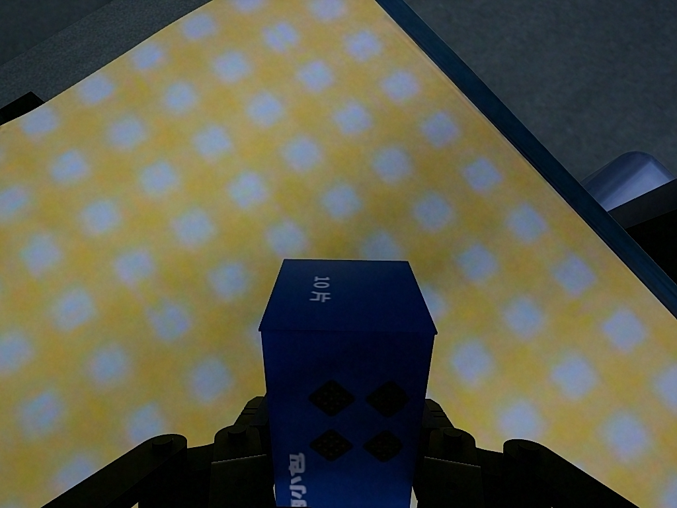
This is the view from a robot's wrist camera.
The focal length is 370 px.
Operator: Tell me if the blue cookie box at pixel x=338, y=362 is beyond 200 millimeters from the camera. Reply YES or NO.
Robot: NO
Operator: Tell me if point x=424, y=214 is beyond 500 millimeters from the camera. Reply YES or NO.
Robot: NO
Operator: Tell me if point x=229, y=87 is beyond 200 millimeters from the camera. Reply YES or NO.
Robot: YES
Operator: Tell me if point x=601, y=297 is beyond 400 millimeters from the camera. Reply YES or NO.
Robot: NO
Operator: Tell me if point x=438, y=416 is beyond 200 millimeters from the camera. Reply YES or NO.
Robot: NO
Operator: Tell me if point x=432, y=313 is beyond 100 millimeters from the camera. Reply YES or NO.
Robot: YES
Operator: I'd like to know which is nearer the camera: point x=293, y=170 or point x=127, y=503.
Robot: point x=127, y=503
